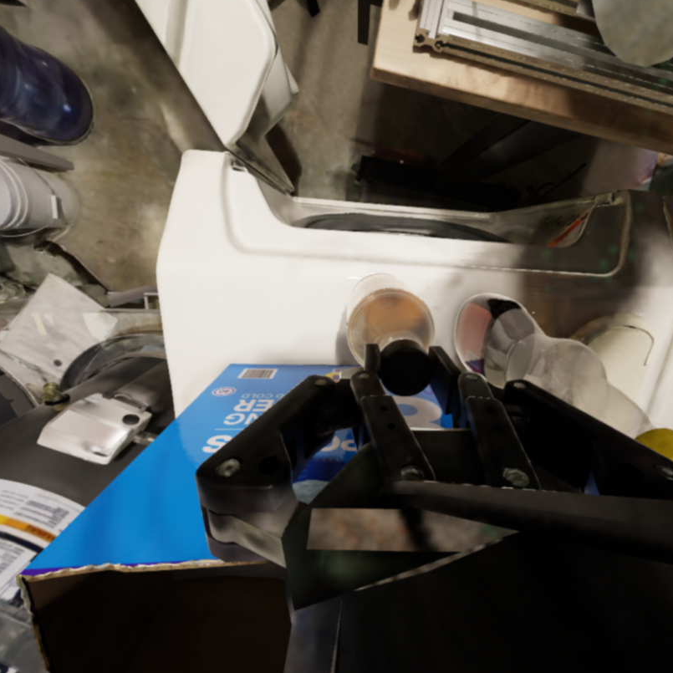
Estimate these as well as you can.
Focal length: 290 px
### What's the forward offset of the open washer door at (237, 83) from the fingertips along the tool axis? No need to be exact.
24 cm

### Compute the x-y correction (gripper frame, no approach) needed to point the gripper at the open washer door at (237, 83). No need to be exact.
Left by 16 cm, then up by 23 cm

